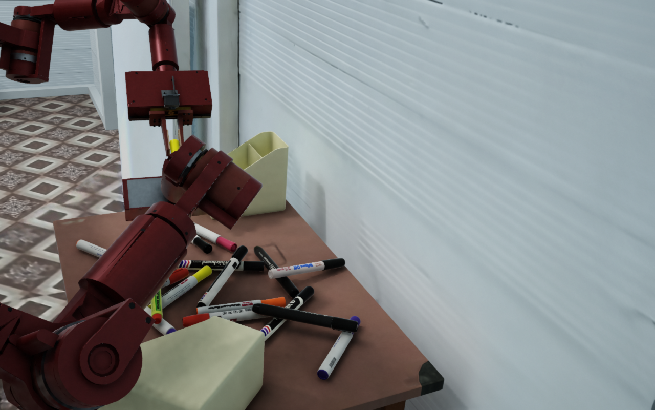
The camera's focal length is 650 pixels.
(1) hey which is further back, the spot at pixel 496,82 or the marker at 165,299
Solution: The marker at 165,299
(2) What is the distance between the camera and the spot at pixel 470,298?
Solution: 872 mm
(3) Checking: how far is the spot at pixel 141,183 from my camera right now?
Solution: 877 mm
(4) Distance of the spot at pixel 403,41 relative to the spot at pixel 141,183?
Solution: 415 mm
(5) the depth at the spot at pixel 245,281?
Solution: 1029 mm
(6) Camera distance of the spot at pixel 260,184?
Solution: 753 mm
